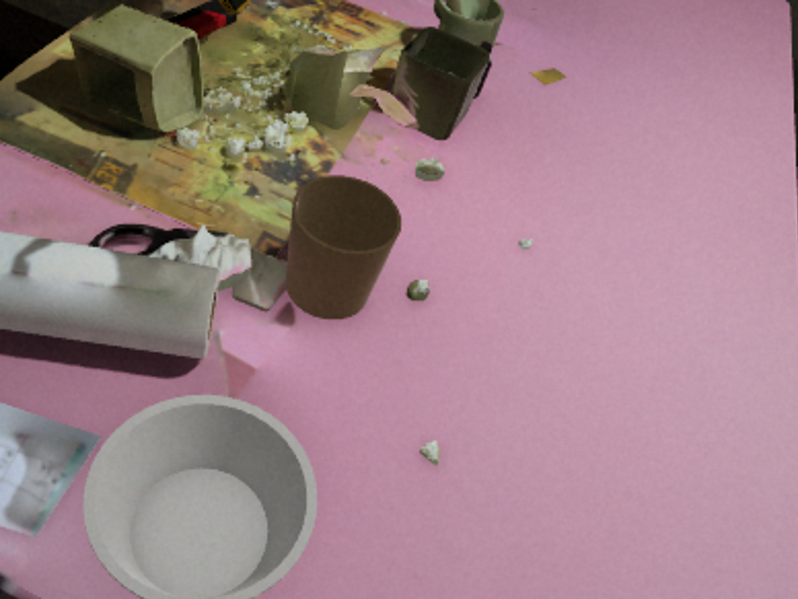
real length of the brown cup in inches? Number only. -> 4.4
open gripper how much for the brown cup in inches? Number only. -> 3.0
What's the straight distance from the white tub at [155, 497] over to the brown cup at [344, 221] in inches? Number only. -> 10.6
